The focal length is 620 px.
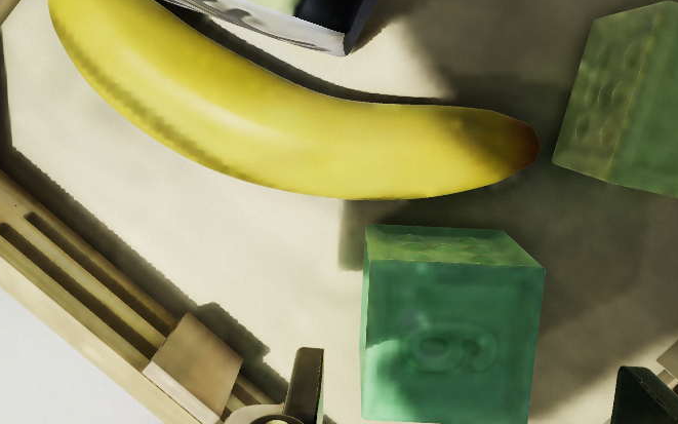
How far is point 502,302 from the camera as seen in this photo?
0.196m

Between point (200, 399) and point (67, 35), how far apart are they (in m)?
0.127

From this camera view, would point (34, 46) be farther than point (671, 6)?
Yes

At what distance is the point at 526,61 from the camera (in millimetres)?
232

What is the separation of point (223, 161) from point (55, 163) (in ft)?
0.260

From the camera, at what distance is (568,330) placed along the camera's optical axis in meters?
0.251

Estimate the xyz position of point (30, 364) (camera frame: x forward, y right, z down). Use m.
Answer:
(0.264, -0.132, 0.065)

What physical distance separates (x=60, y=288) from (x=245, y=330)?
7.5cm

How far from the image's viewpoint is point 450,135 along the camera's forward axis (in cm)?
20.9

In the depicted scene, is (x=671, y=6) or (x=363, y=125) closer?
(x=671, y=6)

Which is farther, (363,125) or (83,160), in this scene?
(83,160)

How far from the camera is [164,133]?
20.7cm

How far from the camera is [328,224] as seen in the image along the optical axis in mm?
245

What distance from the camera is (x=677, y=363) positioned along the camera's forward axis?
24.2 cm

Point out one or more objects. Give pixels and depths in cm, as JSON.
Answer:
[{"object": "green block", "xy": [430, 339], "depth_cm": 19.8}]

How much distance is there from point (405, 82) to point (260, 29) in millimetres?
69

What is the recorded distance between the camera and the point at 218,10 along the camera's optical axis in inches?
7.04

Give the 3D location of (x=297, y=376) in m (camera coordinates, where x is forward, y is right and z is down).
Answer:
(0.140, -0.009, 0.037)
